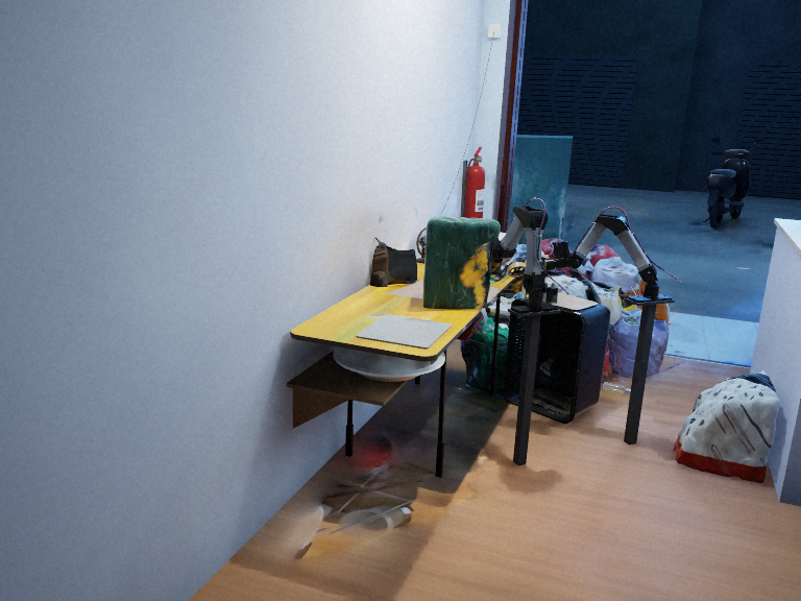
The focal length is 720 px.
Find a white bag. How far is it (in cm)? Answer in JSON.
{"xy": [743, 445], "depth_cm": 311.0}
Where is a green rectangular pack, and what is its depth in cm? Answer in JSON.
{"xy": [448, 245], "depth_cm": 287.7}
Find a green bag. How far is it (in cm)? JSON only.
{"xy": [471, 351], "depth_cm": 393.4}
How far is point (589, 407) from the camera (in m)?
3.736
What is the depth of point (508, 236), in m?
3.073
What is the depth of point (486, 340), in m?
3.929
